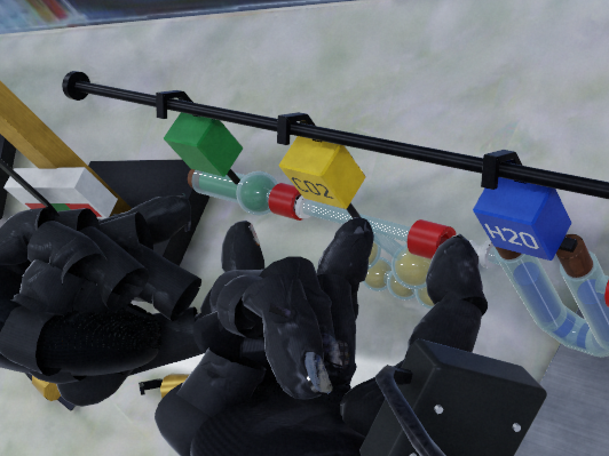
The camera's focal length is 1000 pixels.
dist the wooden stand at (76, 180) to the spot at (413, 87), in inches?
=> 10.1 inches
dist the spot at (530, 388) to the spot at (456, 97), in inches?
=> 18.4 inches
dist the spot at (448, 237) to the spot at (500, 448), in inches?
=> 7.9 inches
